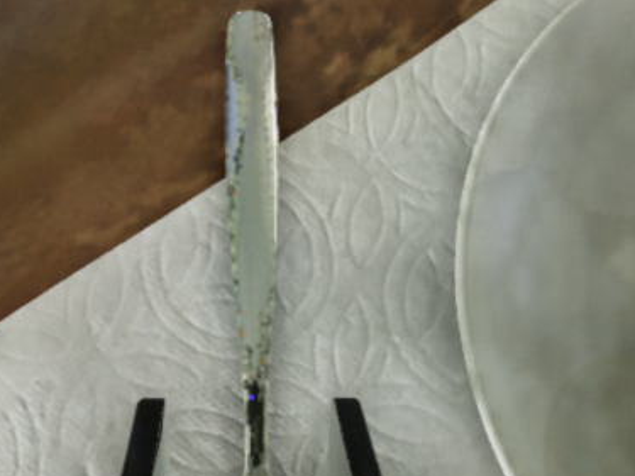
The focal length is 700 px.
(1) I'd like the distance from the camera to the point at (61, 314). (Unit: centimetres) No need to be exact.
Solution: 20 cm
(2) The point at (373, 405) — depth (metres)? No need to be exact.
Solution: 0.20 m
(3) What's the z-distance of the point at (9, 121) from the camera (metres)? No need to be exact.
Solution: 0.21 m
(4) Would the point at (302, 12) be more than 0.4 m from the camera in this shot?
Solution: No
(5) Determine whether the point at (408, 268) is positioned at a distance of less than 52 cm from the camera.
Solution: Yes
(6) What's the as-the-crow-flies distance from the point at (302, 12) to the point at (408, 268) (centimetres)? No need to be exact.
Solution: 9 cm
